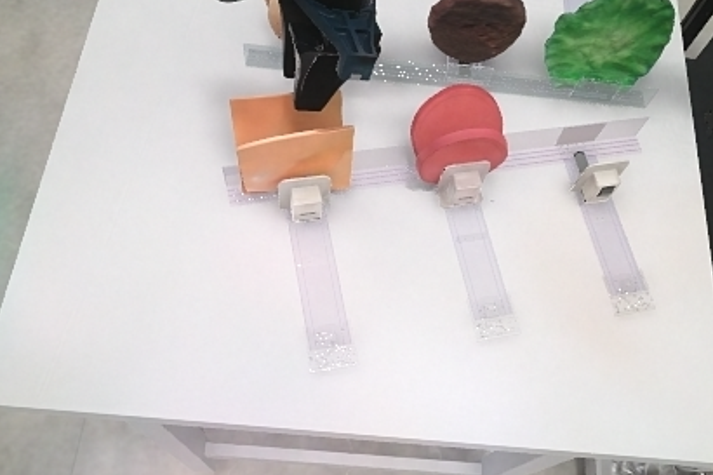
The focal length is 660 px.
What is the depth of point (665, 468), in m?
1.244
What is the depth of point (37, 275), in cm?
51.5
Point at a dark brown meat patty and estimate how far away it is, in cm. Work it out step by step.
Position in the image: (458, 25)
Opposite edges: (427, 22), (526, 22)
Span in the image = 526 - 427 = 99 px
Real span ≈ 8.9 cm
Distance from the camera = focal length · real span / span in the image = 660 · 8.9 / 99 = 59.3 cm
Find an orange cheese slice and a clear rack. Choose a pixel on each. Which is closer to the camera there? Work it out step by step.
Orange cheese slice: at (279, 162), depth ≈ 50.8 cm
Clear rack: at (383, 164), depth ≈ 59.2 cm
Comparison: 50.8 < 59.2
Closer: orange cheese slice
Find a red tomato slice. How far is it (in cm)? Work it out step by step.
Position in the image: (428, 167)
Opposite edges: (415, 163), (507, 144)
Span in the image = √((507 - 415)² + (163 - 144)²) = 94 px
Real span ≈ 7.6 cm
Distance from the camera = focal length · real span / span in the image = 660 · 7.6 / 94 = 53.4 cm
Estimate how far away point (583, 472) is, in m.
1.279
